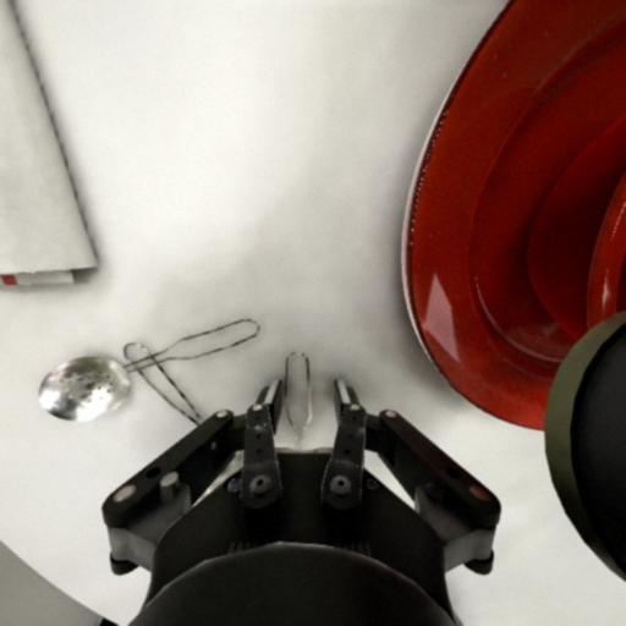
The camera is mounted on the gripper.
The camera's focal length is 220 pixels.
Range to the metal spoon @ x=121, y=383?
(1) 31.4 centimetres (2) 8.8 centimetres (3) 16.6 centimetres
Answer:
3
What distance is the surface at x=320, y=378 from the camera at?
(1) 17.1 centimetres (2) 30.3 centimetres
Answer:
1
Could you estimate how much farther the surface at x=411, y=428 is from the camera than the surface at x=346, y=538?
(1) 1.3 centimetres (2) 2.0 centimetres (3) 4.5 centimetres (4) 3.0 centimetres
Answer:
3
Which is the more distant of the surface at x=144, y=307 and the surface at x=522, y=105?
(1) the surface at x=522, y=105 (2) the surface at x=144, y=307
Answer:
2
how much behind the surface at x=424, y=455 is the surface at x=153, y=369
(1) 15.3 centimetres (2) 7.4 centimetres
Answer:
2
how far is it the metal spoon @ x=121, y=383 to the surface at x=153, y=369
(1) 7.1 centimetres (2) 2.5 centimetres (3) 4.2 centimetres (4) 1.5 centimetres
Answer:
2
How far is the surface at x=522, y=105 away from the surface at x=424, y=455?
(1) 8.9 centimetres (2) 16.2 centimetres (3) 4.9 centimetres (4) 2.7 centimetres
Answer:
2
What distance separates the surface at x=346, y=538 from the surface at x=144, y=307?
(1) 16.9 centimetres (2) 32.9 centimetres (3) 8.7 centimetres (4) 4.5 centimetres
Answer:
1
